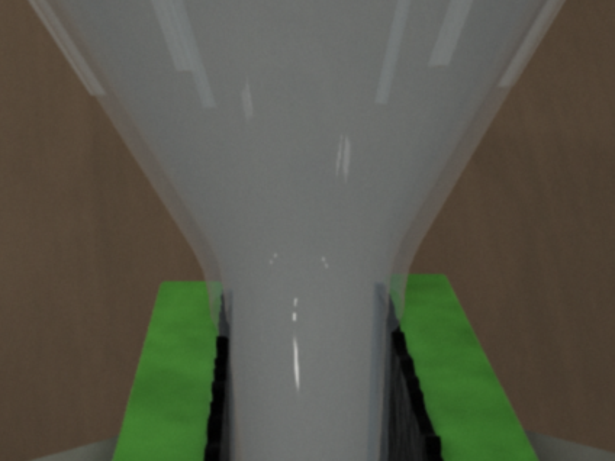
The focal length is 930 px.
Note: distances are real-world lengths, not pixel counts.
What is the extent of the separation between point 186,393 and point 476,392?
0.074ft

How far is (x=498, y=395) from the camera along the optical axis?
73 millimetres

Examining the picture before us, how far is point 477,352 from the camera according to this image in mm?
79

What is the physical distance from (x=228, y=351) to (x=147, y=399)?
0.039 feet

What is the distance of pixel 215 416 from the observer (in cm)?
7.1

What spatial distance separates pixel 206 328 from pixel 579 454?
0.110 feet

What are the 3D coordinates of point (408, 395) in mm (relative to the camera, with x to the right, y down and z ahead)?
(8, 13, 74)

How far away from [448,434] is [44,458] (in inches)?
1.20

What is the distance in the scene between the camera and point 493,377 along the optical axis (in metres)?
0.075

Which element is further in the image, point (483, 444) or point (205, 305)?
point (205, 305)

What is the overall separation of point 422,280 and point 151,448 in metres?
0.038

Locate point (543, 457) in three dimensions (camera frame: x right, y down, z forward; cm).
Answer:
(1.8, 1.7, 7.1)

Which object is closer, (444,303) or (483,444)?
(483,444)

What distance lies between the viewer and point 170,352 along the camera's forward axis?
0.080 m

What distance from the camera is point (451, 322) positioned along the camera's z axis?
85 millimetres

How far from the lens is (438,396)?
72 mm

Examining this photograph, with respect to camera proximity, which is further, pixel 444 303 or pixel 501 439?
pixel 444 303

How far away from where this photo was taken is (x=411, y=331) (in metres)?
0.083

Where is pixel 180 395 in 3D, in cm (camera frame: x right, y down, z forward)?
(-1.0, 1.3, 7.3)

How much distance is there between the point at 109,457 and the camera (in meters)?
0.070
